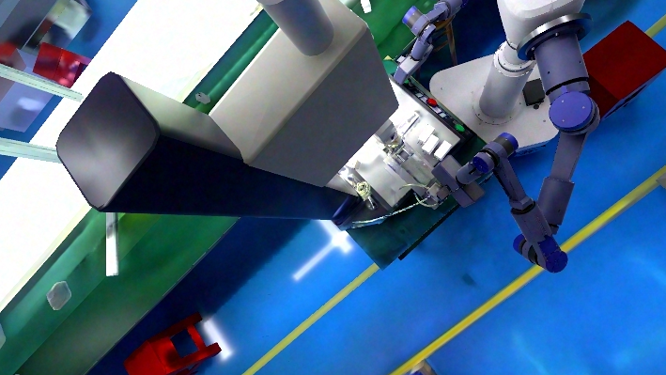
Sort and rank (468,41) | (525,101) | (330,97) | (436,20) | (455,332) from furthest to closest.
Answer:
1. (468,41)
2. (455,332)
3. (525,101)
4. (436,20)
5. (330,97)

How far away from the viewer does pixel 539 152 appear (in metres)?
1.921

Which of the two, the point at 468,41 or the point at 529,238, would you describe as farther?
the point at 468,41

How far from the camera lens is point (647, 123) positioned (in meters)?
1.752

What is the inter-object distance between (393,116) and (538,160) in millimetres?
1208

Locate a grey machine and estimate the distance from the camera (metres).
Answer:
(271, 128), 0.552 metres

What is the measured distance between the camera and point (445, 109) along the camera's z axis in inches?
51.44

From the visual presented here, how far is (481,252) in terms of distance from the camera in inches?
77.46

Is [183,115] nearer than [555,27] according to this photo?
Yes

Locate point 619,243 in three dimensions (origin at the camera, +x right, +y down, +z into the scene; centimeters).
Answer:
(162.2, 32.0, 173.1)

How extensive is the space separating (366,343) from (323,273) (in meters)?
0.555

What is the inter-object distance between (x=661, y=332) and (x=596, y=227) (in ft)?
2.042

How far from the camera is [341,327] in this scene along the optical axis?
2216 mm

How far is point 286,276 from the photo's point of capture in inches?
94.43

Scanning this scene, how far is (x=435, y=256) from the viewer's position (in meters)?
2.058

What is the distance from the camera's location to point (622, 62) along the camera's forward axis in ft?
4.740

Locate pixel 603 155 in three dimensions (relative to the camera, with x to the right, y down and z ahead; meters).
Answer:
(1.578, -0.185, 1.806)

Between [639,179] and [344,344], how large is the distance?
2.057m
